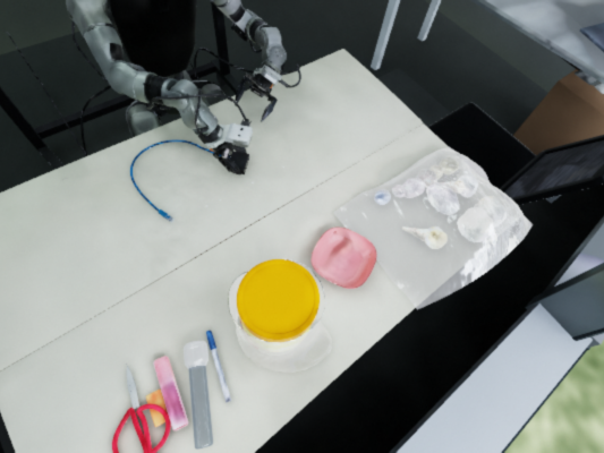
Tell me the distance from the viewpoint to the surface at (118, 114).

Around 203.0 cm.

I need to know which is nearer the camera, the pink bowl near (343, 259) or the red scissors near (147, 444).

The red scissors.

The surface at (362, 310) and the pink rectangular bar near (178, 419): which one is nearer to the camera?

The pink rectangular bar near (178, 419).

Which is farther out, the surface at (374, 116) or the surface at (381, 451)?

The surface at (381, 451).

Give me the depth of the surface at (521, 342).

Around 118.2 cm.

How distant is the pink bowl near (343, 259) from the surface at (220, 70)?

Around 158.4 cm.

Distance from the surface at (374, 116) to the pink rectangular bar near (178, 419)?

Around 92.9 cm.

